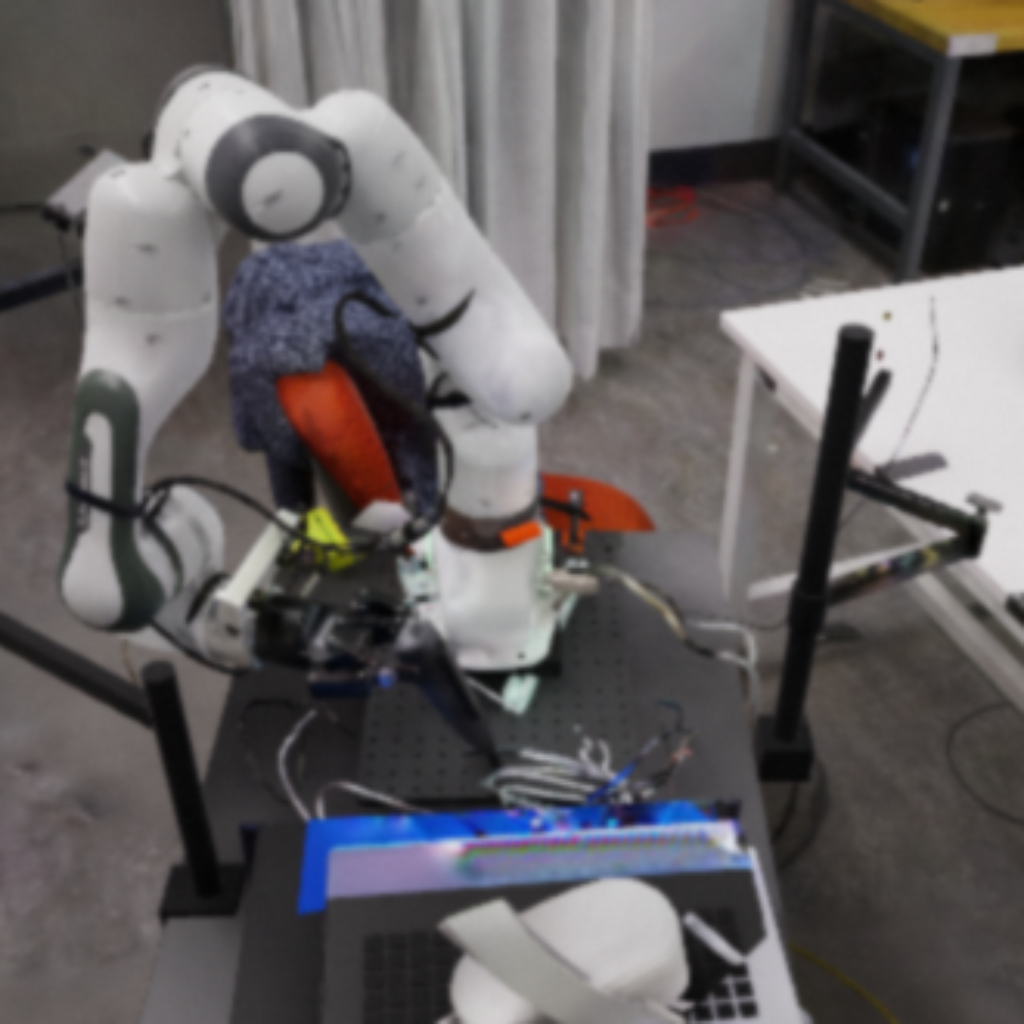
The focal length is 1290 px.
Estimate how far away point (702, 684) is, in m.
1.56
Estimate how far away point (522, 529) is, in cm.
145.6
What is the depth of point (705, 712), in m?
1.52
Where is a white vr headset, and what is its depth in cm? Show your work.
Position in the image: (584, 988)
Edge pixels: (453, 999), (685, 952)
Size in the image = sqrt((685 - 453)**2 + (999 - 952)**2) = 237 px
True size ~ 18.2 cm
Distance from the camera = focal length * true size / size in the image = 1290 * 18.2 / 237 = 99.1 cm
